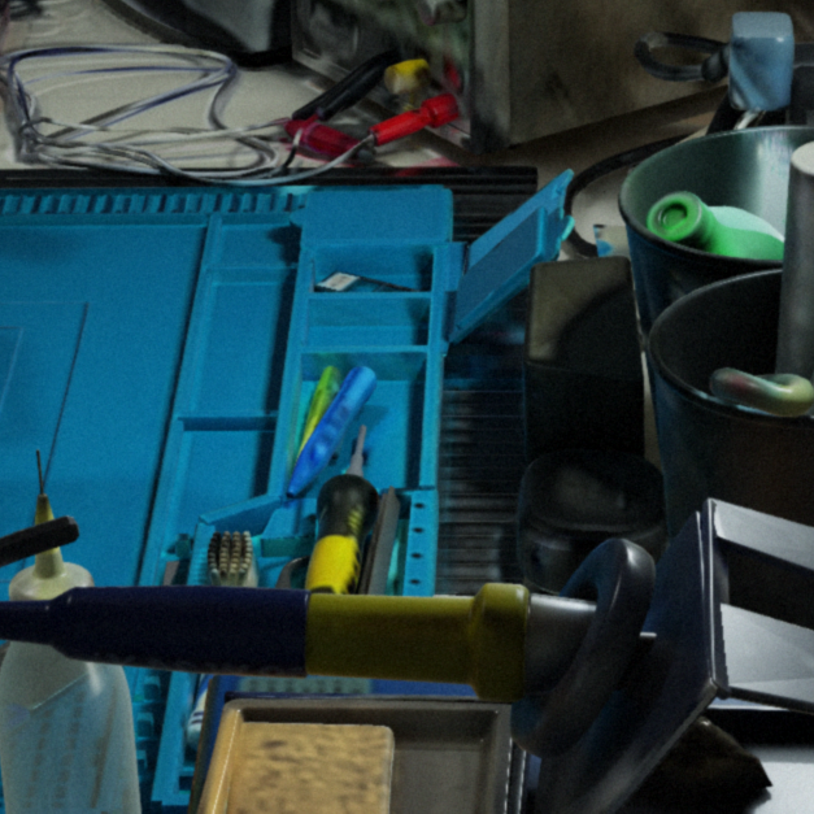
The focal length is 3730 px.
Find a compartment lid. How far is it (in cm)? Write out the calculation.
Location: (519, 248)
Edge pixels: (450, 320), (567, 215)
Size in the image = √((567 - 450)² + (320 - 215)²) = 157 px
Real size ≈ 5.4 cm
Depth = focal length × real size / size in the image = 3730 × 5.4 / 157 = 128.3 cm
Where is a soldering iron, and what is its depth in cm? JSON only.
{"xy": [179, 631], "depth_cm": 80.1}
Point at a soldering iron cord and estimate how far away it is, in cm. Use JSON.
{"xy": [55, 536], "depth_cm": 79.1}
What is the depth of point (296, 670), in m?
0.802
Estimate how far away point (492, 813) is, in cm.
81.5
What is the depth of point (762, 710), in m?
0.850
